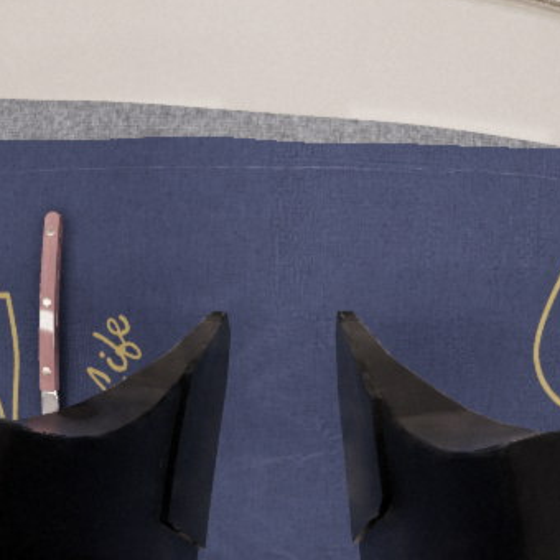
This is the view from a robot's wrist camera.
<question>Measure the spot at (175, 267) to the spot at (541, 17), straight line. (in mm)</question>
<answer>348 mm.</answer>
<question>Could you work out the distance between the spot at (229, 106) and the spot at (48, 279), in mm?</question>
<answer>164 mm.</answer>
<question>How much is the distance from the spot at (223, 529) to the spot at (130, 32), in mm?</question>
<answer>351 mm.</answer>
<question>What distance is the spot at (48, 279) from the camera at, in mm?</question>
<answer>287 mm.</answer>
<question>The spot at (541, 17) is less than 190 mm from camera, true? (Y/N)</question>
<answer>N.</answer>
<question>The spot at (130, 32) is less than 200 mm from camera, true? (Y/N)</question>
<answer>N.</answer>
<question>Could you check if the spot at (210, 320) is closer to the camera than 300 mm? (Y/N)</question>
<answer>Y.</answer>
